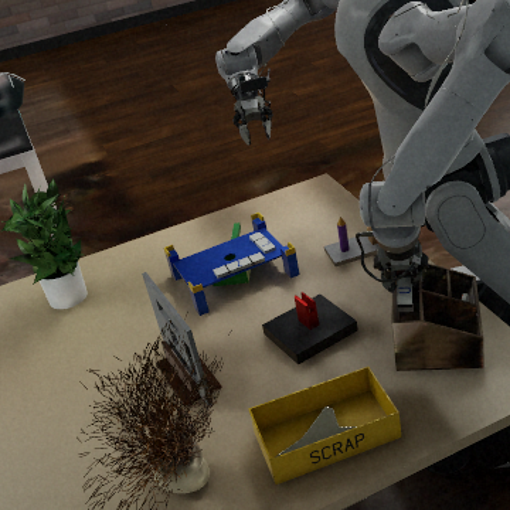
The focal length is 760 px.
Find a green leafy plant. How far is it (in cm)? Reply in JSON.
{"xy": [61, 258], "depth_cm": 170.9}
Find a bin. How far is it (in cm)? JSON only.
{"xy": [272, 421], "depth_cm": 135.4}
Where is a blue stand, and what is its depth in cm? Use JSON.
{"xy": [179, 268], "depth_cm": 174.9}
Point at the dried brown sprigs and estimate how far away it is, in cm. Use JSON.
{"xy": [180, 463], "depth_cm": 120.8}
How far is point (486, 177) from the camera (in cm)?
182.9
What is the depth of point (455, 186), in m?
1.785
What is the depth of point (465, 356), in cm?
140.1
